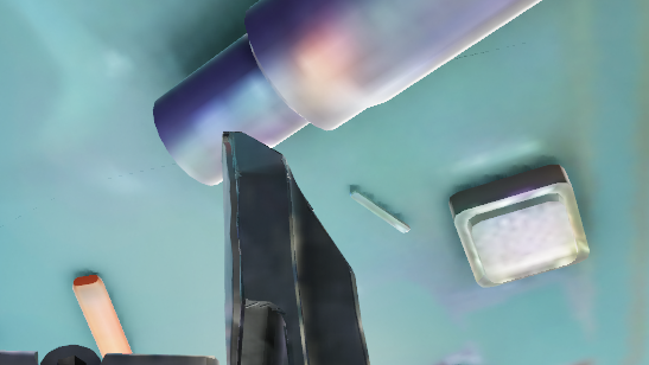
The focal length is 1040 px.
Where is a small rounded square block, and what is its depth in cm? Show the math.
Position in the image: (525, 216)
Edges: (461, 242), (577, 209)
Span in the image = √((577 - 461)² + (242 - 209)²) = 121 px
Physical span ≈ 2.8 cm
Distance = focal length × physical span / span in the image = 1040 × 2.8 / 121 = 24.1 cm
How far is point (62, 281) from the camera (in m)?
0.269
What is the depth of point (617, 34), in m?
0.223
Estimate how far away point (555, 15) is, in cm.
22.0
